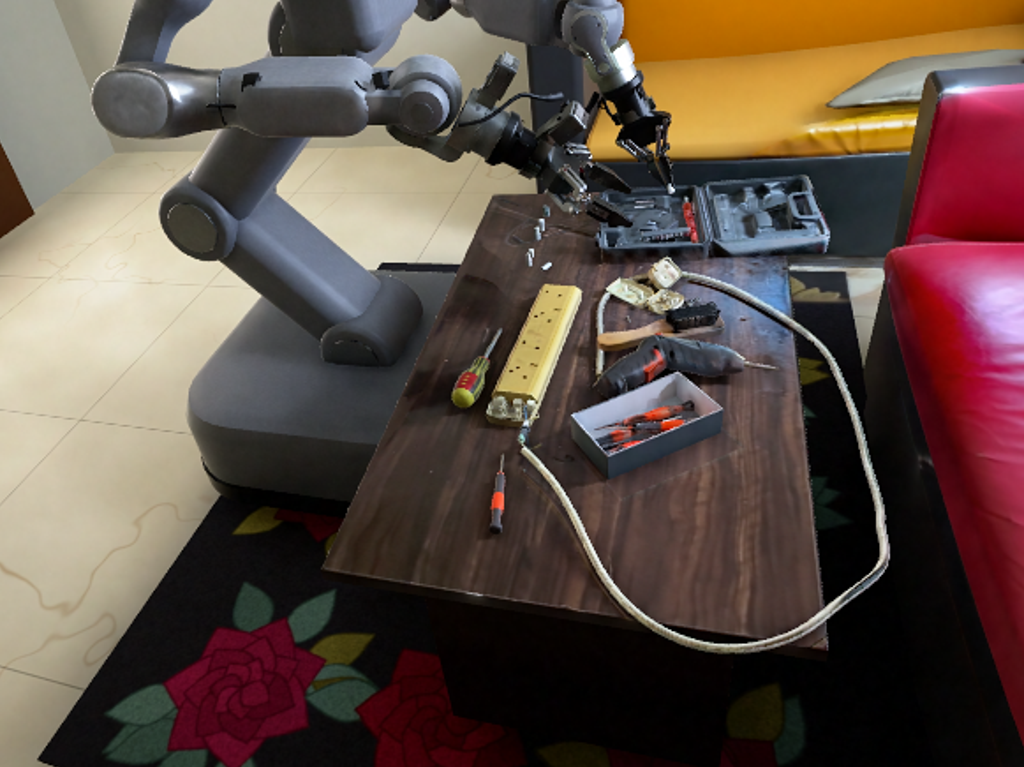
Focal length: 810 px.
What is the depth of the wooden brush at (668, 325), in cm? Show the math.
Actual size ~ 16.9 cm
Edge pixels: (597, 335), (720, 318)
Apparent size = sqrt((720 - 597)**2 + (335 - 318)**2) = 124 px
Depth = focal length * actual size / apparent size = 810 * 16.9 / 124 = 110.4 cm
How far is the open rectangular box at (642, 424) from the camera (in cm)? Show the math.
Actual size ~ 16.5 cm
Edge pixels: (583, 449), (709, 398)
Apparent size = sqrt((709 - 583)**2 + (449 - 398)**2) = 136 px
Depth = focal length * actual size / apparent size = 810 * 16.5 / 136 = 98.3 cm
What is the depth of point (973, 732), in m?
0.927
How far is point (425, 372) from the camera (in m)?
1.163
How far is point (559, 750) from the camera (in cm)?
116.3
